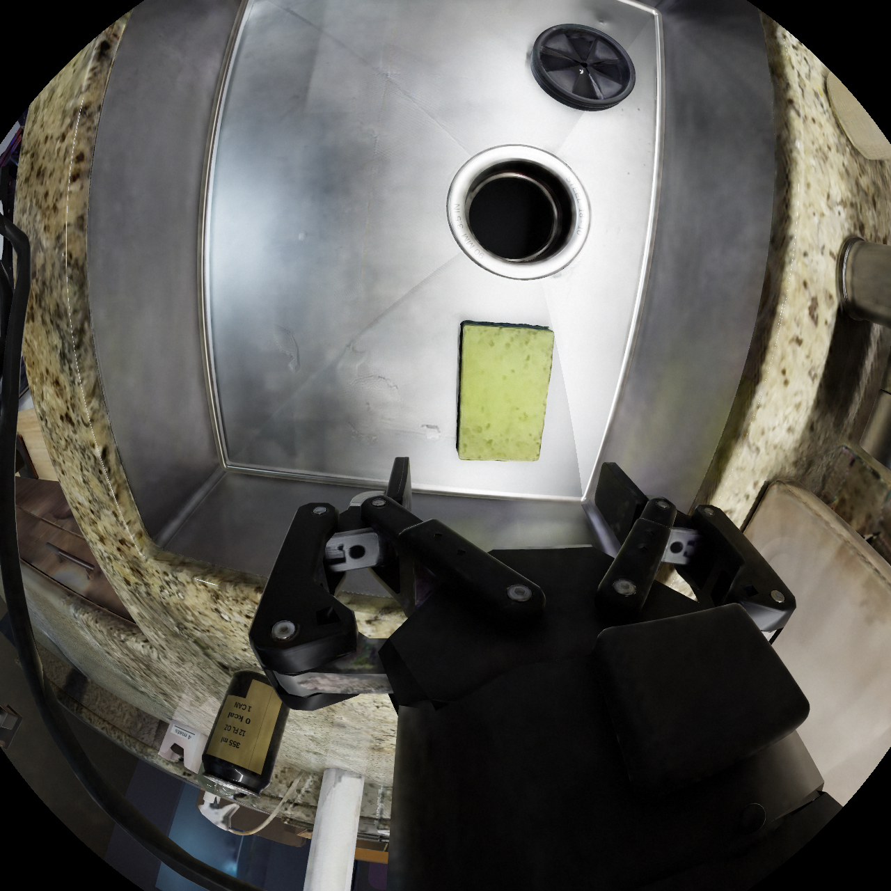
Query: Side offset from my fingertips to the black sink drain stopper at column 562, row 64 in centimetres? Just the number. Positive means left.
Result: -6.5
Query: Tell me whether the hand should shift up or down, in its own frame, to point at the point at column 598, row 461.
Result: down
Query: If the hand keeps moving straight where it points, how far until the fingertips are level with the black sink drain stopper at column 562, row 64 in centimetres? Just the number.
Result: 11.5
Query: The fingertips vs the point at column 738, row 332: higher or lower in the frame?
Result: lower
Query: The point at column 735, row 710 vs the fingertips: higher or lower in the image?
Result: lower
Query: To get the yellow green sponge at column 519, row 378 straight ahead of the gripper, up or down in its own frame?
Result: up
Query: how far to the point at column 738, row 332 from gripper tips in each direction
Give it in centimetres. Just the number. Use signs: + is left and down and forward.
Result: -14.0, -7.4, +1.5
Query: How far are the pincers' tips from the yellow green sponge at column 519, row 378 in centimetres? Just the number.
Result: 13.4
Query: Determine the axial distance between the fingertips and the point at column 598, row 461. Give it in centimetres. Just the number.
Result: 14.9
